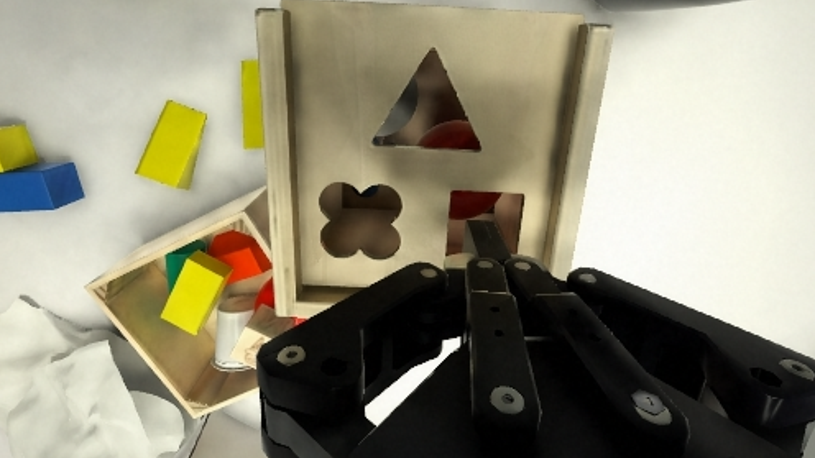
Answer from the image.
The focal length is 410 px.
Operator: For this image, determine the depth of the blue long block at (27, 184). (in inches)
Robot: 11.6
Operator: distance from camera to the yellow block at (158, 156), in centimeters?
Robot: 30.1
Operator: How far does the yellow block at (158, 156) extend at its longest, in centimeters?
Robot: 6.0
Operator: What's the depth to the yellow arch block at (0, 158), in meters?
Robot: 0.290
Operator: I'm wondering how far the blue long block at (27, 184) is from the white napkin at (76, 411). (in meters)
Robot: 0.180
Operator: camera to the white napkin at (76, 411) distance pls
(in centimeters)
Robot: 32.0
